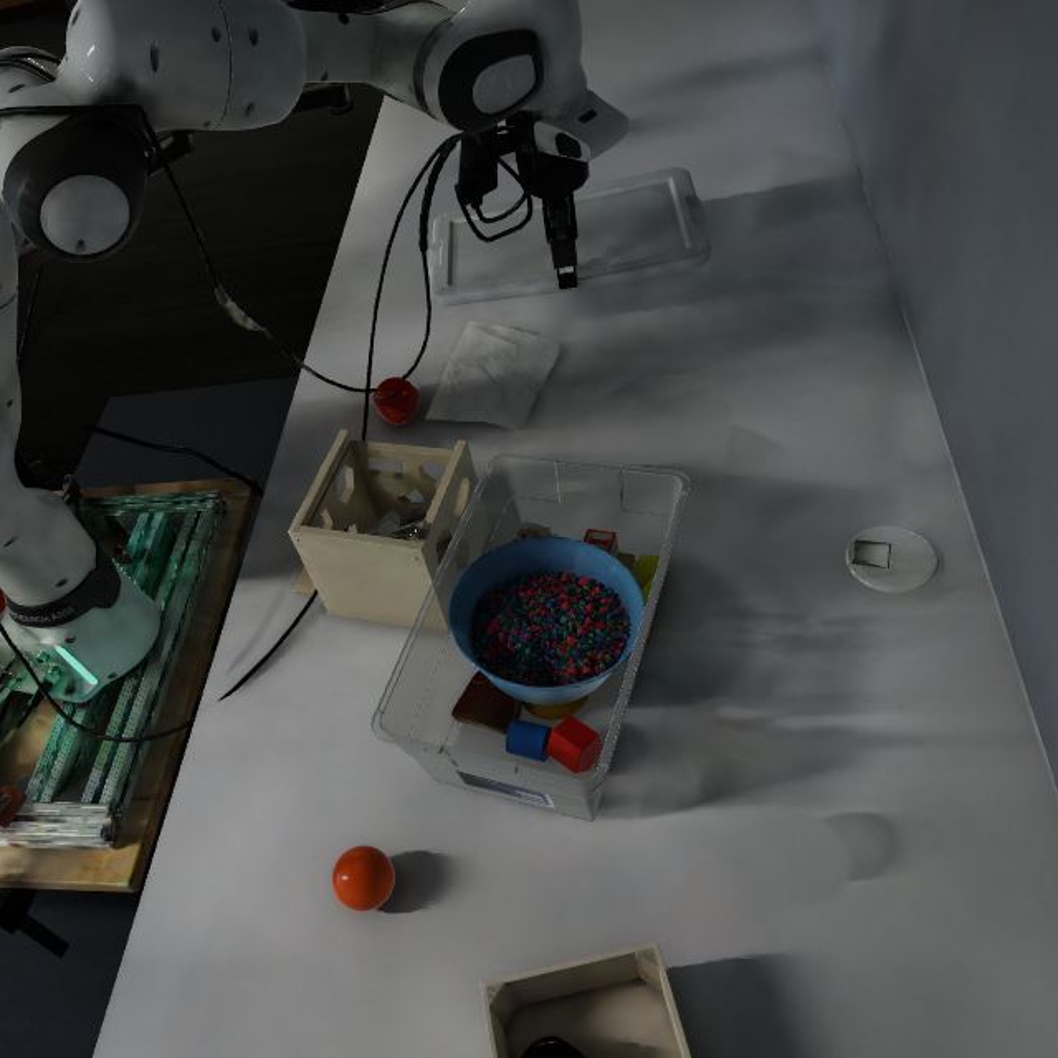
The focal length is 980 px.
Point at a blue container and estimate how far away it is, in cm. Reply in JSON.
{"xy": [470, 617], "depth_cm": 92.1}
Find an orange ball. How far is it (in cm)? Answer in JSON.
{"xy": [351, 883], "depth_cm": 79.5}
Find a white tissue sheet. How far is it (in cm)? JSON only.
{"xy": [483, 367], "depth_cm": 125.0}
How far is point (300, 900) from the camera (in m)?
0.85
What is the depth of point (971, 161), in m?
0.86
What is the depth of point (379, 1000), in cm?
77.5
